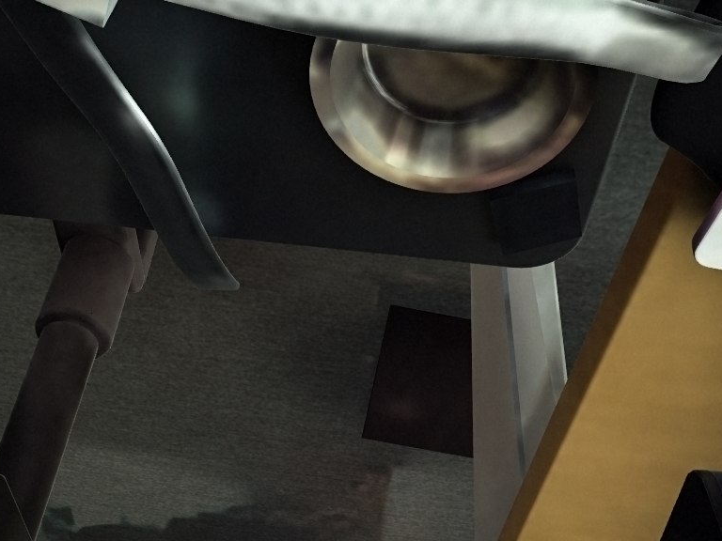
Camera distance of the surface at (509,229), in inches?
10.6

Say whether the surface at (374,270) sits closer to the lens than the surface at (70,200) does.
No

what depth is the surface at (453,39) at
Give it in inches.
7.4

